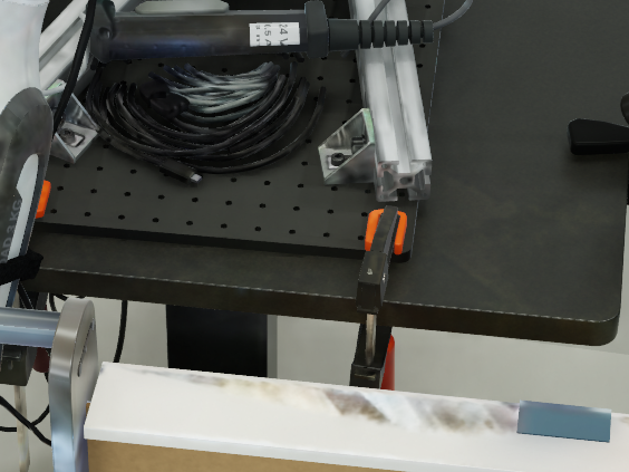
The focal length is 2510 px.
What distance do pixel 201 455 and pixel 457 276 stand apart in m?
0.562

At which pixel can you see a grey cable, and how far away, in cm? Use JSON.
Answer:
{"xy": [379, 7], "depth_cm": 194.0}

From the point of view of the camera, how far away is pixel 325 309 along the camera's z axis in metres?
1.811

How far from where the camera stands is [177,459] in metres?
1.291

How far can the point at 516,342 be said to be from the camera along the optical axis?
276.3cm

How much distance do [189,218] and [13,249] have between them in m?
0.340

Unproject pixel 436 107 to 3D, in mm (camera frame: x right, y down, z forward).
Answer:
(95, -100, 1955)

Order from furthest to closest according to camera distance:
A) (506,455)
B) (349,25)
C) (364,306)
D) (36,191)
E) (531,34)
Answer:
(531,34) > (349,25) > (364,306) > (36,191) > (506,455)

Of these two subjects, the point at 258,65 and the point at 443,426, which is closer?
the point at 443,426

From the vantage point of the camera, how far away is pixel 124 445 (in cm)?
129.0

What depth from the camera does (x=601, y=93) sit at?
1.970 metres

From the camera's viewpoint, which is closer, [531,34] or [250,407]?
[250,407]

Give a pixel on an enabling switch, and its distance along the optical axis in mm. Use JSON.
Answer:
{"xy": [290, 27], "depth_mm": 1891}

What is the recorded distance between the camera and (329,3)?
203.2 centimetres

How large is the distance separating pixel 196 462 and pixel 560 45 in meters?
0.814

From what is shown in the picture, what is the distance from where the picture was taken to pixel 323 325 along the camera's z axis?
2777 millimetres

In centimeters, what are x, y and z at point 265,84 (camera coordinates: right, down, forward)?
(-3.7, -11.5, 190.1)

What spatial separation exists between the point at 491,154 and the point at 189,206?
0.240m

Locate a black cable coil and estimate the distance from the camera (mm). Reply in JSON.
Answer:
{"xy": [244, 92], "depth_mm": 1890}

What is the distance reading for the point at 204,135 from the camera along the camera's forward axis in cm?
187.6
